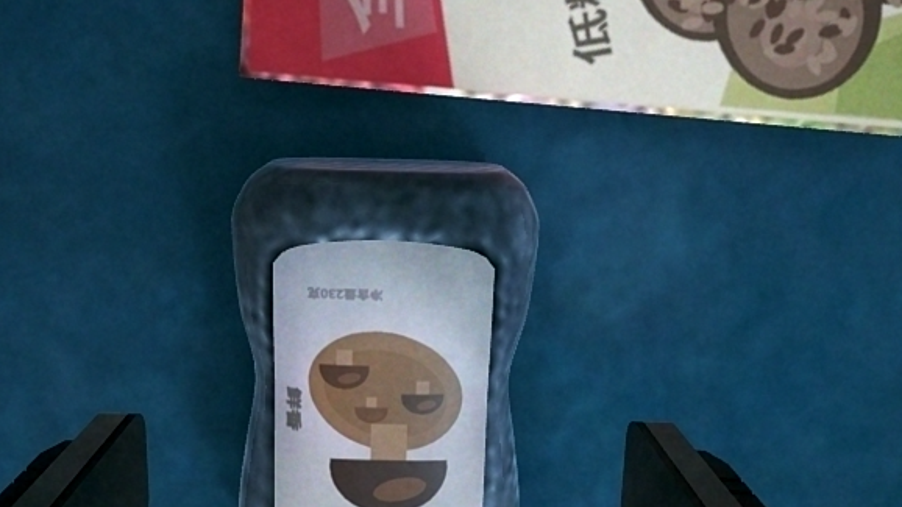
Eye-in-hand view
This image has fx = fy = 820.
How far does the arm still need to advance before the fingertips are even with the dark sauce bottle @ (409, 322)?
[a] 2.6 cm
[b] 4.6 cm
[a] 2.6 cm
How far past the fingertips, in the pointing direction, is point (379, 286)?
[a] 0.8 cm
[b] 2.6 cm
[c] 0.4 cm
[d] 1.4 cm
[b] 2.6 cm
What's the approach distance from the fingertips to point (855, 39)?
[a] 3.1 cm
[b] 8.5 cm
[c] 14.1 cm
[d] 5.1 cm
[a] 3.1 cm
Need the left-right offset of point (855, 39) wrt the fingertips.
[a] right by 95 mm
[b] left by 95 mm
[a] right by 95 mm
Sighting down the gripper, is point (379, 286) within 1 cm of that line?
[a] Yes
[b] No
[b] No
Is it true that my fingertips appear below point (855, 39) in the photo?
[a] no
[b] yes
[b] yes
